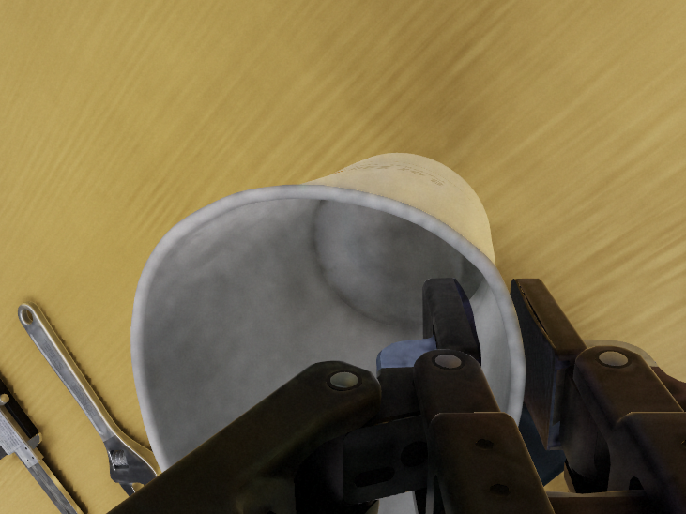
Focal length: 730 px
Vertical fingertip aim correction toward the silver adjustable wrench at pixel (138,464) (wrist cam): Down.
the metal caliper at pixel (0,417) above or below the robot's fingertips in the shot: Below.
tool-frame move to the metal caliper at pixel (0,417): 26.0cm left, 20.3cm down, 25.1cm forward.
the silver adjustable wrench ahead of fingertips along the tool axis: 20.4cm.
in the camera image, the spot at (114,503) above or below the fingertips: Below.
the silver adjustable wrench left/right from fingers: 15.5cm left.
